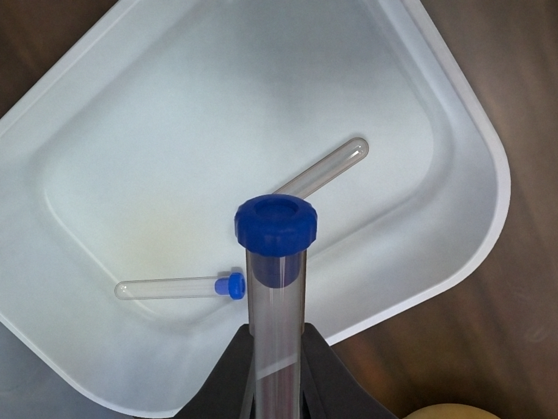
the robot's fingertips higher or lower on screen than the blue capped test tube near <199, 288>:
lower
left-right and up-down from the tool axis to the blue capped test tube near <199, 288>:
42 mm to the left; 92 mm down
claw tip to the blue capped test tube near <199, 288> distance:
178 mm
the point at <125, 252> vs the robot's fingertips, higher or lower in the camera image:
higher
